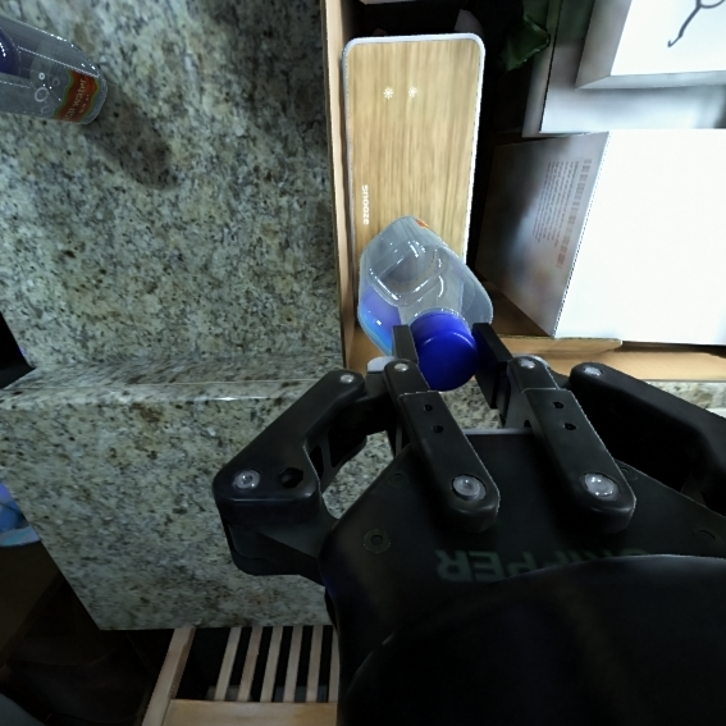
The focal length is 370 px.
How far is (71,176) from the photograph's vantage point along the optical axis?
43.6cm

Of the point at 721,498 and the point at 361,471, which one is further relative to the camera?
the point at 361,471

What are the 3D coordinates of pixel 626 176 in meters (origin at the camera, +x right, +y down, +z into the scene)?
(0.167, -0.118, 0.233)

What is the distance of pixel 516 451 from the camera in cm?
9.1

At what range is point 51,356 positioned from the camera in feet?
1.802

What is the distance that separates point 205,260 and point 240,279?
4.8 centimetres

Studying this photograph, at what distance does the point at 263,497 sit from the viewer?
0.078 m

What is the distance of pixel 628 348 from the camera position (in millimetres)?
304

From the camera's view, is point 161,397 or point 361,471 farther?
point 361,471

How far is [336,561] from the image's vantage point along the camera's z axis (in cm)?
6.8

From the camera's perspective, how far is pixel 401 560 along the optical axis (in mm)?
67

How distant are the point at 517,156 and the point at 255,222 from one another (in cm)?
30.2

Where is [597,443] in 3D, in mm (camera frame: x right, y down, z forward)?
(52, 18, 82)

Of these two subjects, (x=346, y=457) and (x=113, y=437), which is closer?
(x=346, y=457)

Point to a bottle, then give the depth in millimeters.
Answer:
(401, 275), 184 millimeters

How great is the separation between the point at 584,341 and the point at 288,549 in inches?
10.51

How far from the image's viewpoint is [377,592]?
0.063 m

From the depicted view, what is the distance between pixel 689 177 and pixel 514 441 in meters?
0.257
